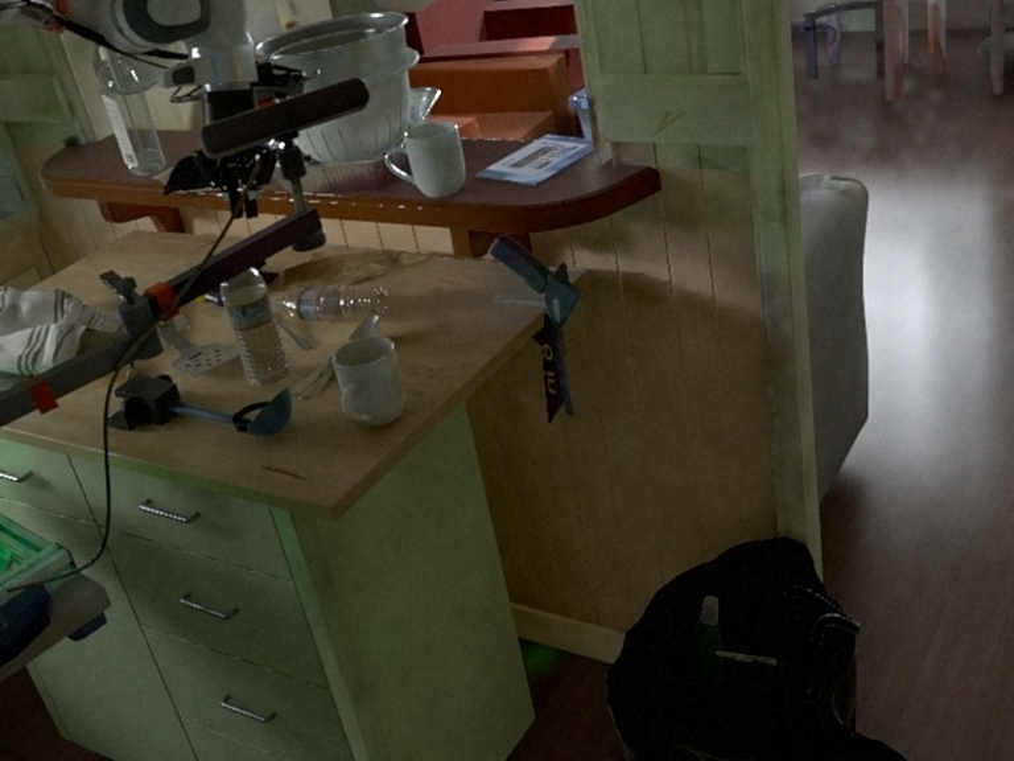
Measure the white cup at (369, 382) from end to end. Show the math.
True size ~ 12.1 cm
Opposite edges: (360, 338), (379, 425)
Size in the image = sqrt((379 - 360)**2 + (425 - 338)**2) = 89 px
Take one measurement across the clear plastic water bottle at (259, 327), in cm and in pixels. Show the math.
True size ~ 6.2 cm
Opposite edges: (233, 336), (275, 322)
Size in the image = sqrt((275 - 233)**2 + (336 - 322)**2) = 44 px
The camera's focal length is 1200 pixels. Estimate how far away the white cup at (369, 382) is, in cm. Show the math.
Depth = focal length * true size / size in the image = 1200 * 12.1 / 89 = 163.1 cm
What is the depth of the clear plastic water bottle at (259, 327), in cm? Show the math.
Depth = focal length * true size / size in the image = 1200 * 6.2 / 44 = 169.1 cm
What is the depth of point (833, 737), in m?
1.901
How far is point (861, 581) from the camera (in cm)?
252.3
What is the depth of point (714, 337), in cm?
190.8
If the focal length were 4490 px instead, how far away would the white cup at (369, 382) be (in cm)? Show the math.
Depth = focal length * true size / size in the image = 4490 * 12.1 / 89 = 610.4 cm
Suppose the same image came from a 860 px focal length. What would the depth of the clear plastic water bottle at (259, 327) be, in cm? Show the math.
Depth = focal length * true size / size in the image = 860 * 6.2 / 44 = 121.2 cm
